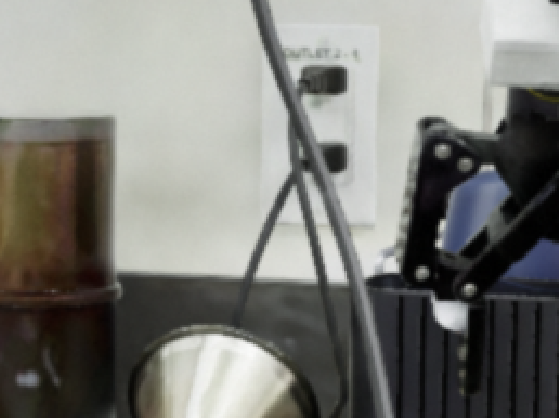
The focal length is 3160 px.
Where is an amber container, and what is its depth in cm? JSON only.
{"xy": [20, 213], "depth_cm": 167.6}
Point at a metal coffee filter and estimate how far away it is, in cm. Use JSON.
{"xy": [204, 399], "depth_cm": 164.8}
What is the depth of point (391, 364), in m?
1.35
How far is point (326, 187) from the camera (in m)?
0.87
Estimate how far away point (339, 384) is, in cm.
184.8
